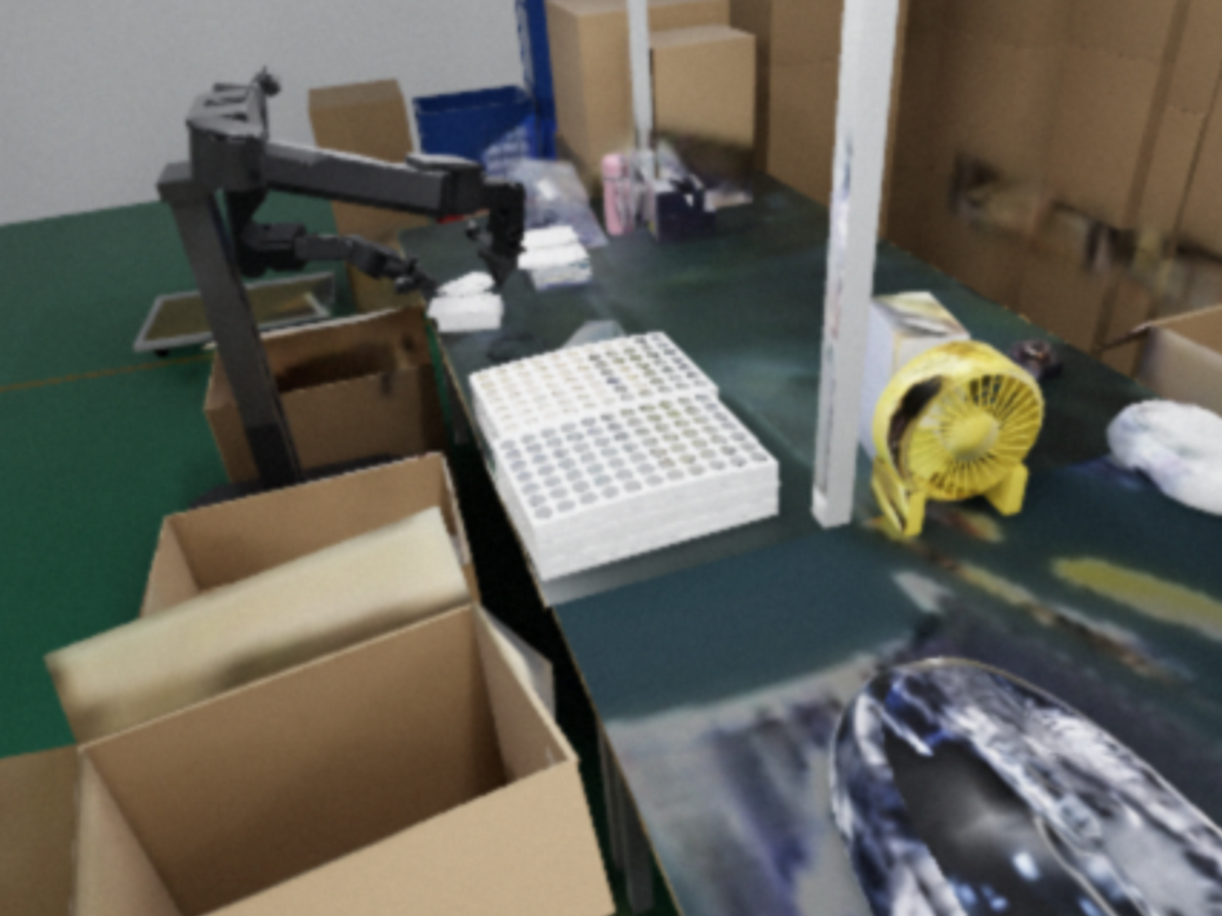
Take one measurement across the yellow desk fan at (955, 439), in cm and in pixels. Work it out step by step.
Real size ≈ 24.3 cm
Edge pixels: (953, 500), (960, 340)
Size in pixels = sqrt((960 - 953)^2 + (500 - 340)^2) = 160 px
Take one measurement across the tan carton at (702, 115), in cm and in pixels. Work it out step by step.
Real size ≈ 29.8 cm
Edge pixels: (652, 118), (752, 114)
Size in pixels = sqrt((752 - 652)^2 + (118 - 114)^2) = 100 px
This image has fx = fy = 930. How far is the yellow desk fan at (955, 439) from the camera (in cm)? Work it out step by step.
Distance from the camera = focal length * real size / size in pixels = 930 * 24.3 / 160 = 141.2 cm
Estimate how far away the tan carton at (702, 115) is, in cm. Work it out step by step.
Distance from the camera = focal length * real size / size in pixels = 930 * 29.8 / 100 = 277.1 cm
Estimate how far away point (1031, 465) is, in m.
1.574
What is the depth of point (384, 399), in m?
2.646
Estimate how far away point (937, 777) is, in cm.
96.8
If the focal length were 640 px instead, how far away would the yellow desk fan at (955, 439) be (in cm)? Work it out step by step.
Distance from the camera = focal length * real size / size in pixels = 640 * 24.3 / 160 = 97.2 cm
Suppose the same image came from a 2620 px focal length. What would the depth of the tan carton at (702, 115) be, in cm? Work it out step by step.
Distance from the camera = focal length * real size / size in pixels = 2620 * 29.8 / 100 = 780.8 cm
